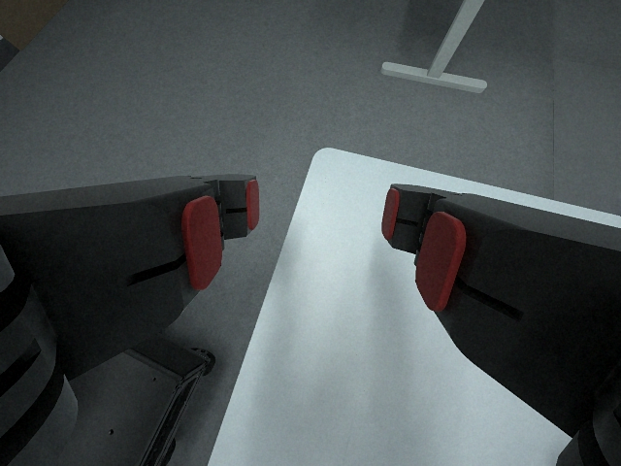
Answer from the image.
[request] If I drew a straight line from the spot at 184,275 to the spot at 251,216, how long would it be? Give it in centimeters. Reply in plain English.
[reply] About 7.5 centimetres, straight-line.
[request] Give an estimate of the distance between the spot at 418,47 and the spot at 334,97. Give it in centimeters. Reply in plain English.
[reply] My estimate is 74.0 centimetres.
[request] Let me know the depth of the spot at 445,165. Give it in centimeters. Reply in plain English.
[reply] The camera is 116.9 centimetres from the spot at 445,165.
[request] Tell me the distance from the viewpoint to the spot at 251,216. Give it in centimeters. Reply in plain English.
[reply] Roughly 14.0 centimetres.
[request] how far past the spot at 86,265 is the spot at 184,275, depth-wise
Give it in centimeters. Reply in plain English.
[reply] Depth difference is 2.1 centimetres.
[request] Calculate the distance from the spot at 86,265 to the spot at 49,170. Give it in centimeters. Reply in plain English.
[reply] They're about 196.6 centimetres apart.
